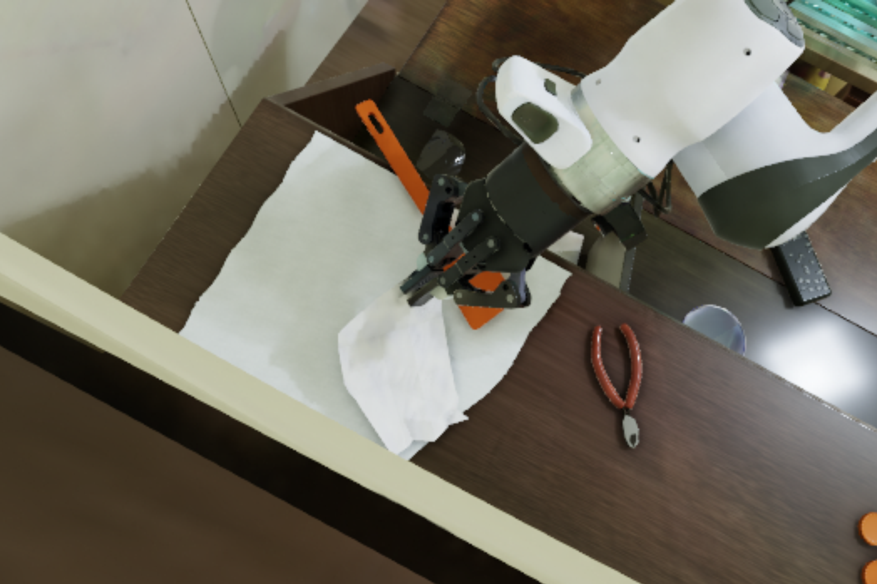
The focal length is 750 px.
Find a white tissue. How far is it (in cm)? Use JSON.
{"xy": [389, 352], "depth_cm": 69.8}
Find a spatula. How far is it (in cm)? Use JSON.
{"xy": [422, 196], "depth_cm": 76.1}
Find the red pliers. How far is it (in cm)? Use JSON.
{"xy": [630, 422], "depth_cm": 73.5}
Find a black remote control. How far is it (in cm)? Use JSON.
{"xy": [799, 268], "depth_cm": 106.5}
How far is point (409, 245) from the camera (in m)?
0.755
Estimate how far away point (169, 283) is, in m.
0.721
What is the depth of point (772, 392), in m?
0.768
